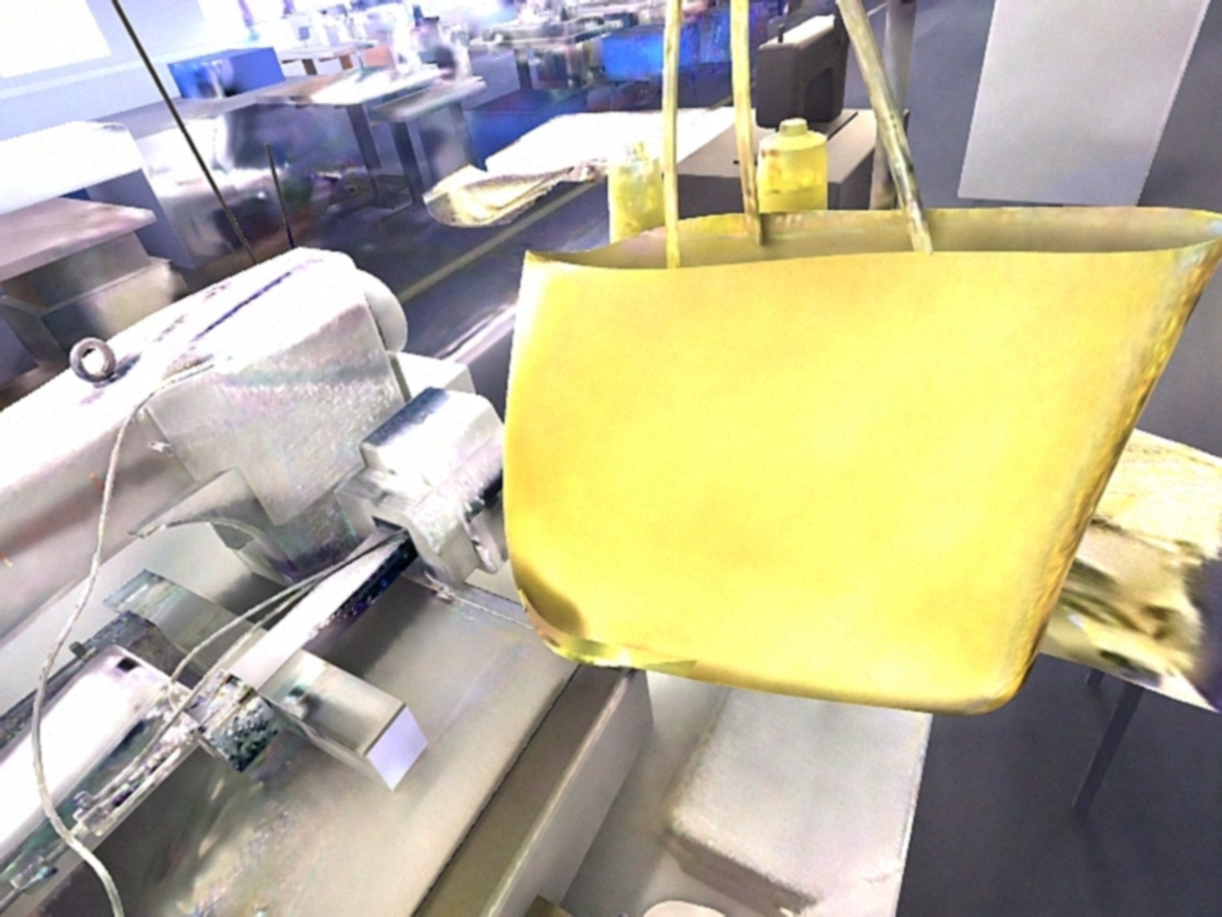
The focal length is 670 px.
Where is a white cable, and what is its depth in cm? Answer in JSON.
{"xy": [140, 403], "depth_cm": 50.8}
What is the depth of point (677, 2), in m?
0.379
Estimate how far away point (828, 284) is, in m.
0.425
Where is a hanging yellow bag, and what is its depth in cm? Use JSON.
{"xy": [879, 398], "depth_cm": 42.1}
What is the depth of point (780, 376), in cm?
44.0
